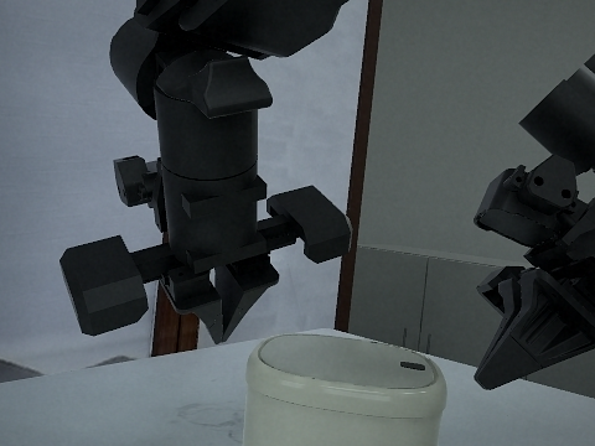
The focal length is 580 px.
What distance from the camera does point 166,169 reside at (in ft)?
1.069

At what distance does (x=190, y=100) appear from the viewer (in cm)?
28.9

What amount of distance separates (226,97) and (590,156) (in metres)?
0.258

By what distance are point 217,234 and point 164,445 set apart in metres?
0.287

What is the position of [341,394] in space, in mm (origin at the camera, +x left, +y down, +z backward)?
(-25, 98, -329)

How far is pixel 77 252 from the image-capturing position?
0.348 m

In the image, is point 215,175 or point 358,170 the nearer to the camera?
point 215,175

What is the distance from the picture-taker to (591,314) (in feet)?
1.131

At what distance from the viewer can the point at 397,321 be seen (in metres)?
2.267

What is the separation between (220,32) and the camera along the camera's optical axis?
0.929 ft

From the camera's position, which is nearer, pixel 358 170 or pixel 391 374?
pixel 391 374

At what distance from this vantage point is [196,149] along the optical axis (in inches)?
12.05

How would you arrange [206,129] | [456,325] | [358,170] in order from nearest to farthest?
[206,129], [358,170], [456,325]

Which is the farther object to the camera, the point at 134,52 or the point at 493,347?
the point at 493,347

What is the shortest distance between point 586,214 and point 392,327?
196.7 cm

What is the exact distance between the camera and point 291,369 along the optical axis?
1.148 ft

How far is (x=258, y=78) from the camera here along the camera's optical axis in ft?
0.936

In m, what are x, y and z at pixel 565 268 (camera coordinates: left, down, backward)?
(-0.167, 0.028, -0.361)

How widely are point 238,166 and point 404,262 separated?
6.551 ft

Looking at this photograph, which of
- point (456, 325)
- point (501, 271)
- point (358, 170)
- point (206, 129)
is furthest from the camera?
point (456, 325)

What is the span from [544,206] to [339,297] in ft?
3.168

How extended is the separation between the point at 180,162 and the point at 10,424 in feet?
1.246

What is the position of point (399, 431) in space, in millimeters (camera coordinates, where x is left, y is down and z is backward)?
(-58, 120, -331)
